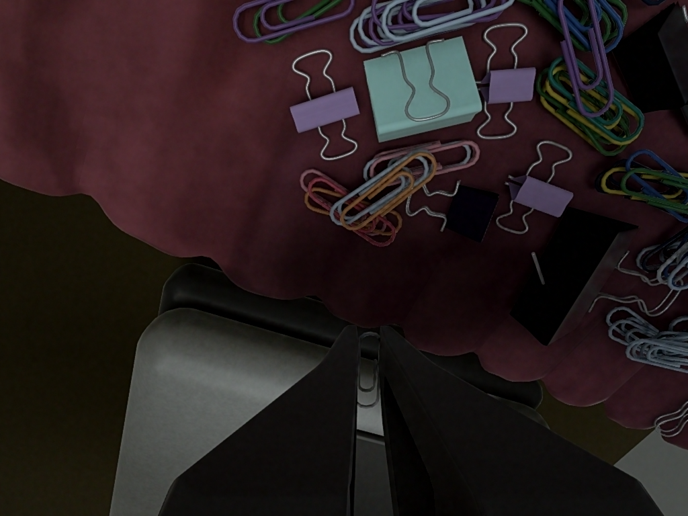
### How far is the teal paper clip seen at [556, 60] in front of your fingers, counting only the direction they point?
0.007 meters

### gripper to the teal paper clip seen at [556, 60]: go left or go right?
right

### What's the sideways correction so the jaws line up with the mint binder clip seen at [447, 76]?
right: 0.018 meters

### In 3D, how far are the fingertips from the large black binder clip seen at [576, 264]?
0.063 meters

### What's the straight-line gap from fingertip to the purple binder clip seen at [543, 193]?
0.064 meters

### In the gripper's frame of reference, is the teal paper clip seen at [556, 60] up or down from the jaws' axis, and how much?
up: 0.075 meters

### How far ahead of the fingertips is the mint binder clip seen at [447, 76], measured along the gripper's pointing direction?
0.010 meters

